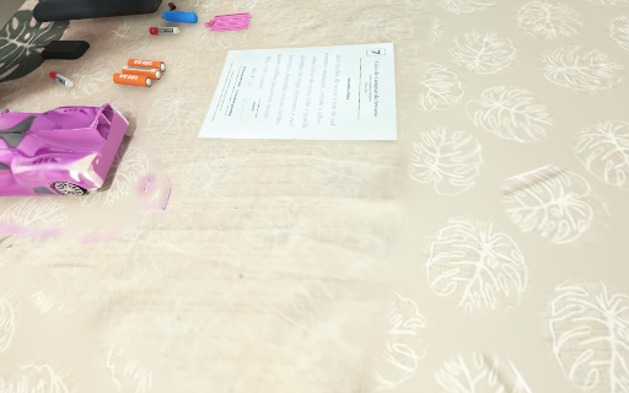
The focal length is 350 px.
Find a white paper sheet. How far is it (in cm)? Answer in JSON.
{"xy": [340, 100], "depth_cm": 40.0}
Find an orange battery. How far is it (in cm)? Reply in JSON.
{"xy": [155, 75], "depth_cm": 44.8}
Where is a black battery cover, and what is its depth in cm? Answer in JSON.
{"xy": [64, 46], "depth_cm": 50.9}
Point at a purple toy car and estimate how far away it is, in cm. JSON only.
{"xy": [41, 166], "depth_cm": 33.4}
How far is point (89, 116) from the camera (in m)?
0.370
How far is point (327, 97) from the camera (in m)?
0.405
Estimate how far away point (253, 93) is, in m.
0.422
